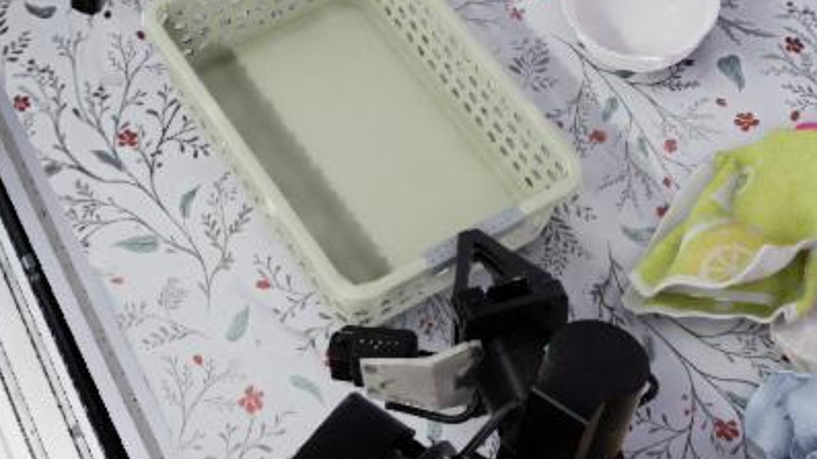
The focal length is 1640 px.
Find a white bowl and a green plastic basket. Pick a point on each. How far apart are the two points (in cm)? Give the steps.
White bowl: at (655, 13), depth: about 126.8 cm
Green plastic basket: at (394, 130), depth: about 121.4 cm
Gap across the image: about 22.1 cm
Depth gap = 126.8 - 121.4 = 5.4 cm
Distance = sqrt(gap across the image^2 + depth gap^2) = sqrt(22.1^2 + 5.4^2) = 22.8 cm
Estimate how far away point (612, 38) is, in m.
1.258
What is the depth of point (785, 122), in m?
1.218
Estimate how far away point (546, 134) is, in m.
1.122
